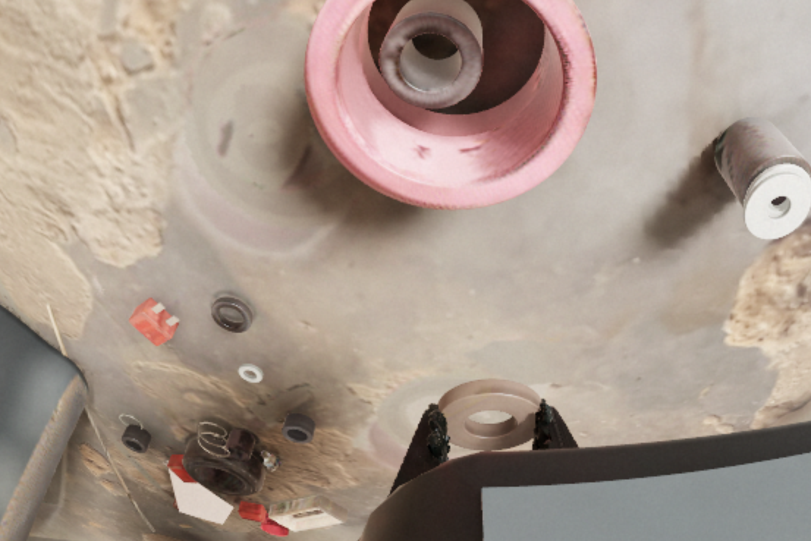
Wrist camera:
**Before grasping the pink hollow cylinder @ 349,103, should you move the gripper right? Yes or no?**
no

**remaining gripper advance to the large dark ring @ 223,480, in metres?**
0.090

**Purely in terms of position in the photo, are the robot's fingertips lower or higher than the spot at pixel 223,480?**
higher

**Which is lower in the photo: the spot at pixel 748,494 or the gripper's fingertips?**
the spot at pixel 748,494

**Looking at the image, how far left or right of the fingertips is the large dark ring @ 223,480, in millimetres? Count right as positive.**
-173

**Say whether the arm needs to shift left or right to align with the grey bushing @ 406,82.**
left

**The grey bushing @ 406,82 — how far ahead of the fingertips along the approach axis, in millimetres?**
70

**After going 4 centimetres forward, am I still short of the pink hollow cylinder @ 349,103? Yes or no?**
yes

